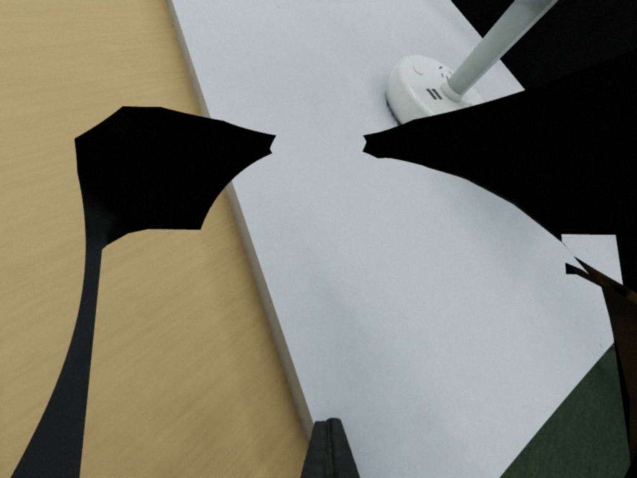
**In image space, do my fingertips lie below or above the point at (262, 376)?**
Below

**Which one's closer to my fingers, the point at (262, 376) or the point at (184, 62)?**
The point at (262, 376)

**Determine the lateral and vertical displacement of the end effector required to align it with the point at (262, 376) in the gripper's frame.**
Left by 3.2 centimetres; down by 1.6 centimetres

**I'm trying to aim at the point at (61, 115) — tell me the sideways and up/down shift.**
Left by 15.4 centimetres; up by 11.3 centimetres

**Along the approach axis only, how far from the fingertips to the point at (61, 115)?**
About 10.5 centimetres

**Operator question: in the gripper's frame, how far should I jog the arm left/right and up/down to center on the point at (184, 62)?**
Left by 10.9 centimetres; up by 15.9 centimetres

